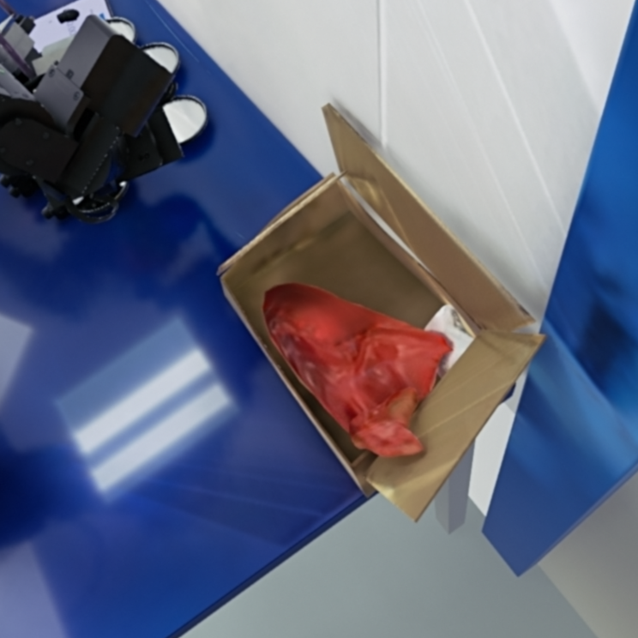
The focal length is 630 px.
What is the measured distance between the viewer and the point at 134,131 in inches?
20.19

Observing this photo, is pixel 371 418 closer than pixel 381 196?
Yes

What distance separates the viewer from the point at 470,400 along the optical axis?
44.4cm

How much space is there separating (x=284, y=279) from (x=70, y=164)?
23.6cm

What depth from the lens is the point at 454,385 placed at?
0.47 meters

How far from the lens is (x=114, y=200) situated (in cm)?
60.7

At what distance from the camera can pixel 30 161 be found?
45.2cm

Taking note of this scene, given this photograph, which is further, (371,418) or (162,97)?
(162,97)

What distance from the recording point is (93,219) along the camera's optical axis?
22.36 inches

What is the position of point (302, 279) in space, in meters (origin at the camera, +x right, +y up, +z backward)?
(-0.016, 0.039, -0.647)

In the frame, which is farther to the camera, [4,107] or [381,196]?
[381,196]

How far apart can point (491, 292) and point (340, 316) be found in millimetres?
150

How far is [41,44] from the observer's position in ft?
2.96

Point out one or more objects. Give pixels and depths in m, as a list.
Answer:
- red plastic bag (342, 357): 0.545 m

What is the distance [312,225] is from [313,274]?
0.05m

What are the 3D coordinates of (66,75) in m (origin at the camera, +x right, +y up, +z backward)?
(-0.186, 0.179, -0.478)

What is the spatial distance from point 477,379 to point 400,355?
79 mm

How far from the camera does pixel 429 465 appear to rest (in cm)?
43.0
